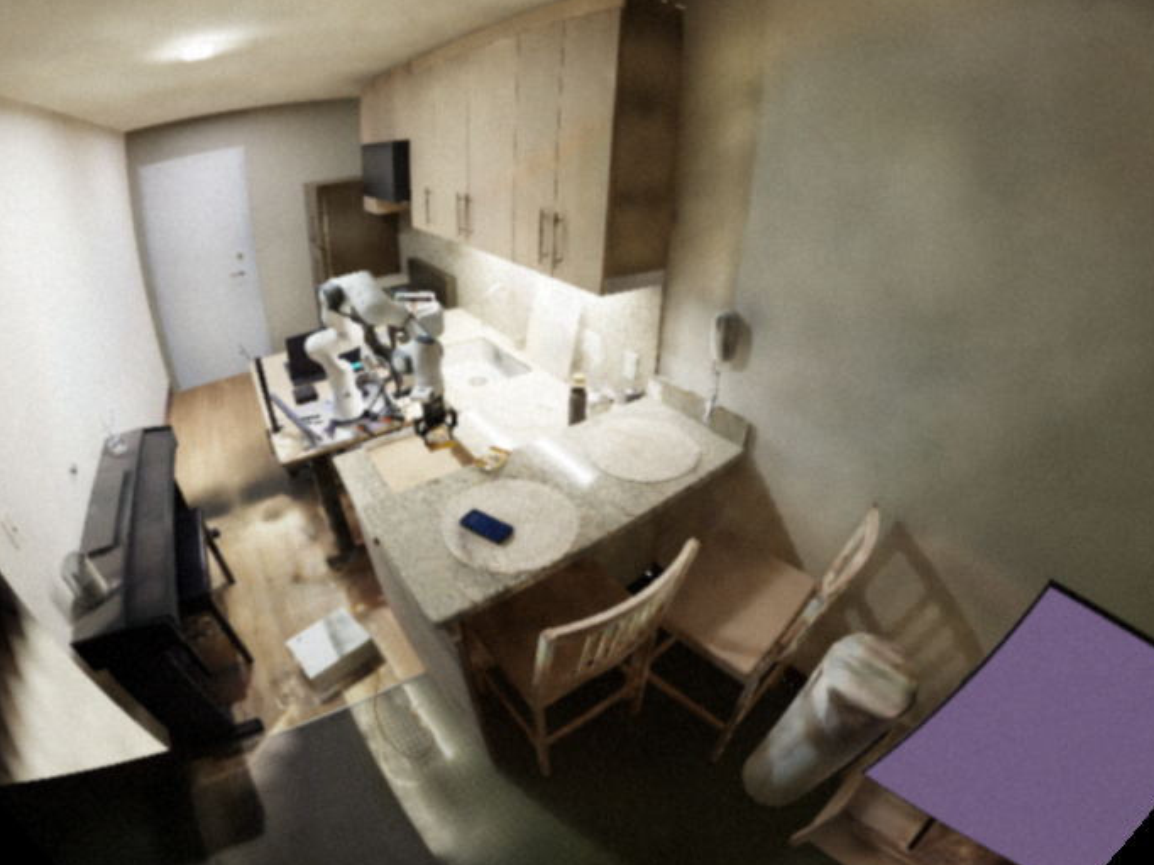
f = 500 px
Question: i need the depth for the cabinet door at (537, 195)
In meters, please.
Answer: I'd estimate 1.74 m.

Question: Edge to edge, how wide is the woven placemat at (552, 523) (meters)?
Answer: Roughly 0.38 m.

Question: the depth at the woven placemat at (552, 523) (meters)?
Answer: Around 1.31 m.

Question: How far from the camera would you say the chair at (733, 617) is (meters)?
Answer: Around 1.37 m.

